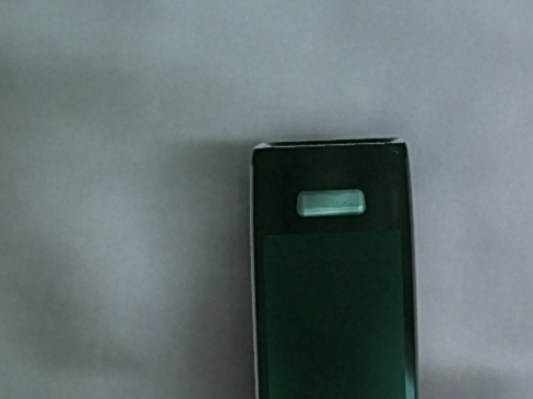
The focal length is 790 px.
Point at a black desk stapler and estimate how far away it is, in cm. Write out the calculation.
Location: (362, 313)
Opposite edges: (255, 372), (419, 370)
Span in the image = √((419 − 255)² + (372 − 370)²) = 164 px
Real span ≈ 2.5 cm
Distance = focal length × real span / span in the image = 790 × 2.5 / 164 = 12.0 cm
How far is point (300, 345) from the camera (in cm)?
12.1
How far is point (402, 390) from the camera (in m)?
0.121
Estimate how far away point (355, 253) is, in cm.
12.3
